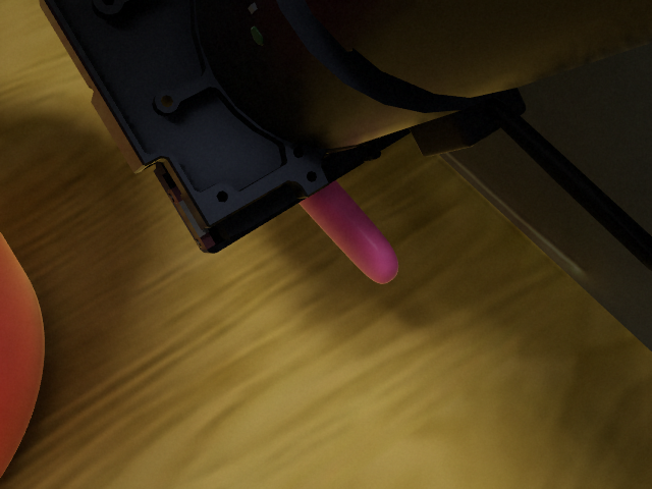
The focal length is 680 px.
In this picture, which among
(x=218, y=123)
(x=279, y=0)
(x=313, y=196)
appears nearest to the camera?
(x=279, y=0)

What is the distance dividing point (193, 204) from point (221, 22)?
0.124ft

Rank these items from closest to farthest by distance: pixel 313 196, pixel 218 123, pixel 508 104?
pixel 508 104 < pixel 218 123 < pixel 313 196

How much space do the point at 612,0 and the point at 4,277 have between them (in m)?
0.211

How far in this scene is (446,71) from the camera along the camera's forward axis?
0.091m

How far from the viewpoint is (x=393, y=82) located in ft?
0.361

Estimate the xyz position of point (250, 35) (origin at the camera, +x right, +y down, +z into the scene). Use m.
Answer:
(-0.013, -0.036, 0.117)

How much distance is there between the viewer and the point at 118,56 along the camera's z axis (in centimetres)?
14.1

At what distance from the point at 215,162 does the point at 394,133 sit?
5.3cm

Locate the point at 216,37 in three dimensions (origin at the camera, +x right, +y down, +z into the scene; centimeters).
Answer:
(-2.1, -4.0, 13.3)

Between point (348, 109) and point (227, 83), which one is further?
point (227, 83)

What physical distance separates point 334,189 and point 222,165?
57 mm

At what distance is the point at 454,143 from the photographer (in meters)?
0.128

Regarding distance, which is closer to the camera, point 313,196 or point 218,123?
point 218,123

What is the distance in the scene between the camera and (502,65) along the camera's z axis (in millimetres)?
85

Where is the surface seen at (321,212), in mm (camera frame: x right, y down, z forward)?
(-1, -10, 202)

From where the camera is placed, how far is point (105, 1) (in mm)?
141

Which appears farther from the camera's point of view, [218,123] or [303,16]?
[218,123]

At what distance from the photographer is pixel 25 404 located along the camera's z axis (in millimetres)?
240

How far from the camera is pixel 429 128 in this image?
0.436 ft

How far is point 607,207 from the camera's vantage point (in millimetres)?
114

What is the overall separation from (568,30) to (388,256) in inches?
4.83
